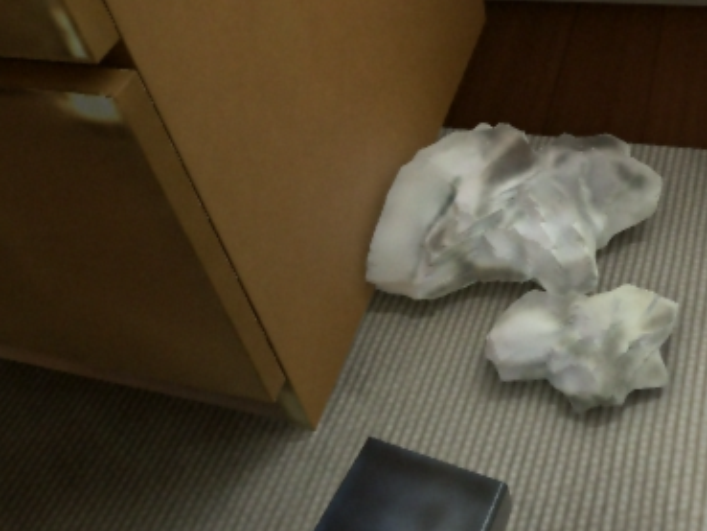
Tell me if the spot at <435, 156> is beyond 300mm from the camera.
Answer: yes
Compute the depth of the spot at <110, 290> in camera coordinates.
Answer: roughly 425mm
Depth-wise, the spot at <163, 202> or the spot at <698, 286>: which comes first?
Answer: the spot at <163, 202>
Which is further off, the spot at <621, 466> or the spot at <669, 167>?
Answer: the spot at <669, 167>
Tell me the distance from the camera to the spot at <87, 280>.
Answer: roughly 426mm
